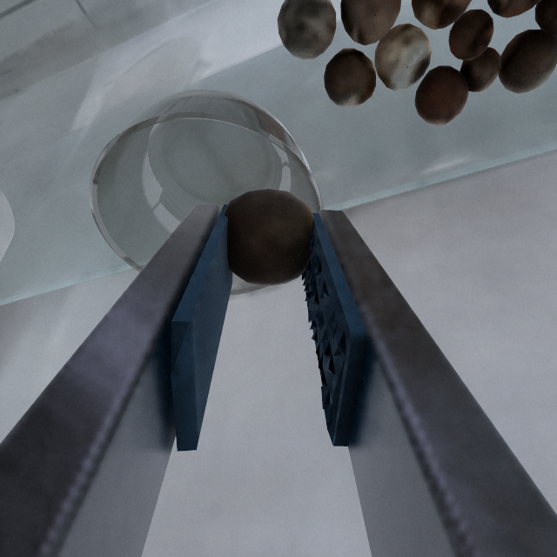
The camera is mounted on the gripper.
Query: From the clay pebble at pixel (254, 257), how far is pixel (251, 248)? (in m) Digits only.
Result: 0.002
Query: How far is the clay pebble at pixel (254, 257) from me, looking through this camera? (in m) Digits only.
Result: 0.081
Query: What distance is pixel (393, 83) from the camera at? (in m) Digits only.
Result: 0.158
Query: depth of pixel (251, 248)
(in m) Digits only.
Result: 0.080
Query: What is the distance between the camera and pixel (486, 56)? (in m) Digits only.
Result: 0.156
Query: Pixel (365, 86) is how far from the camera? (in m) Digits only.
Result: 0.159
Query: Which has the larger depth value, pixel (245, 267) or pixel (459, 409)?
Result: pixel (245, 267)
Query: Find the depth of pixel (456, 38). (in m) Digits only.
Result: 0.152
